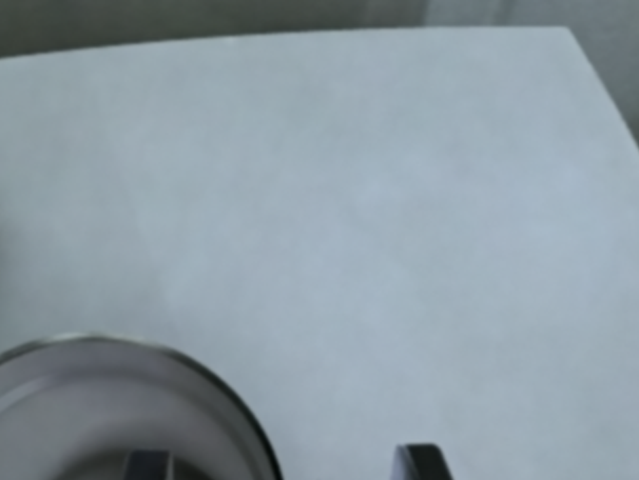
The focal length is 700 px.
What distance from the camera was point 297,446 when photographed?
24.3 cm

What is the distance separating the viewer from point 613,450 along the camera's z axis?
0.254 meters

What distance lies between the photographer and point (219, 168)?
305mm

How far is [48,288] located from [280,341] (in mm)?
96

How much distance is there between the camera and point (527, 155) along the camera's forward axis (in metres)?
0.330

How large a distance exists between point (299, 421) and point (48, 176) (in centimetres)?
15.5

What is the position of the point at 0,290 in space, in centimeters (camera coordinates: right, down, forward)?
(-12.8, 2.1, 26.0)

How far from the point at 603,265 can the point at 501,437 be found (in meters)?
0.098

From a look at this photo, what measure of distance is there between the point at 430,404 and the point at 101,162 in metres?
0.176

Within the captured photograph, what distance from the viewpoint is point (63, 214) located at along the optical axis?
283 mm

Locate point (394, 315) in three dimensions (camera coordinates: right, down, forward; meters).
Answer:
(0.030, 0.030, 0.276)

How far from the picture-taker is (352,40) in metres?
0.359

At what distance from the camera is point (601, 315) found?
0.287m

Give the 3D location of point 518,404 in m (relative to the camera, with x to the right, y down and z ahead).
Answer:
(0.079, 0.064, 0.261)

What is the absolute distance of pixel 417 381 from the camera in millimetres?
262

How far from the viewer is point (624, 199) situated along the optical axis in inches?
12.71

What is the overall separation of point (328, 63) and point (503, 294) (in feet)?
0.482

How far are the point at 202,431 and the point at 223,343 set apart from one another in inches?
3.16
